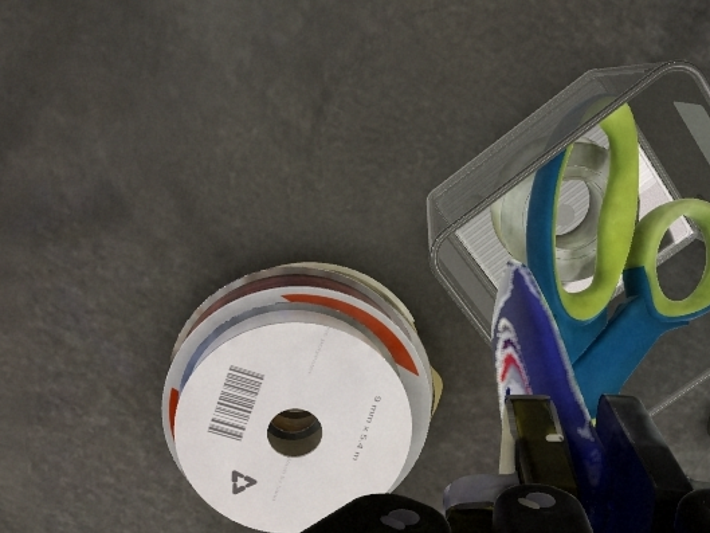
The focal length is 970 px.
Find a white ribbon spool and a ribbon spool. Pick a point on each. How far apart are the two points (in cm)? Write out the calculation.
White ribbon spool: pixel (299, 353), depth ≈ 32.5 cm
Ribbon spool: pixel (238, 294), depth ≈ 35.0 cm
Difference across the image ≈ 3.3 cm
Depth difference = 35.0 - 32.5 = 2.5 cm
Total distance = √(difference across the image² + depth difference²) = √(3.3² + 2.5²) = 4.1 cm
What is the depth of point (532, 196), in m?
0.328
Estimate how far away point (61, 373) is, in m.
0.387
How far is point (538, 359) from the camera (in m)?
0.194
